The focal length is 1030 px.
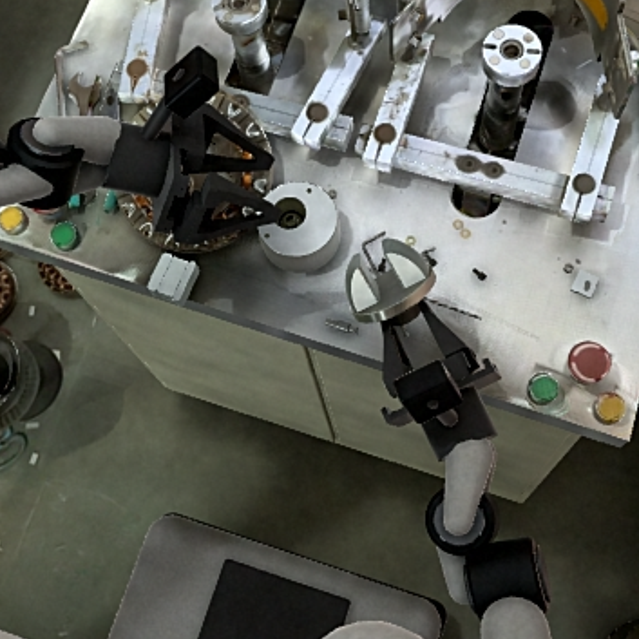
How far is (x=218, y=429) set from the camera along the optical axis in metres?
1.83

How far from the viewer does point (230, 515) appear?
1787 millimetres

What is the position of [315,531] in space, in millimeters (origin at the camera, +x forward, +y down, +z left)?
(1768, 362, 6)

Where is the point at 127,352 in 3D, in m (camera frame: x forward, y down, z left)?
(1.890, 0.060, 0.352)

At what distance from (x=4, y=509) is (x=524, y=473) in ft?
3.07

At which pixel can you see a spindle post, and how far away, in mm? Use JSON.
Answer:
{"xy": [507, 47], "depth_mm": 975}

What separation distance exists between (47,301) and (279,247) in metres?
1.04

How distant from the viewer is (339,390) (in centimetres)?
130.8

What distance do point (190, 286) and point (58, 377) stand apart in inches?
36.48

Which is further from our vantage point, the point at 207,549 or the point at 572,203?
the point at 207,549

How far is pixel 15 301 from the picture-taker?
6.352 ft

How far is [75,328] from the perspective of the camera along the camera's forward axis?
6.270ft

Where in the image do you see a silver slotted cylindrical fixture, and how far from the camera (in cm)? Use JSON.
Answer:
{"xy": [366, 308], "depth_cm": 89.1}

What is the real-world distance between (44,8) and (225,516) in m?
1.12

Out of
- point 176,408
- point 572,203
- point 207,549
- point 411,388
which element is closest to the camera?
point 411,388

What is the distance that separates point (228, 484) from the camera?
1.80 meters

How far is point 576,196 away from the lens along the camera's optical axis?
38.59 inches

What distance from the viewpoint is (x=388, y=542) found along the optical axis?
5.752 ft

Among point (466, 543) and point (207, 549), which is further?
point (207, 549)
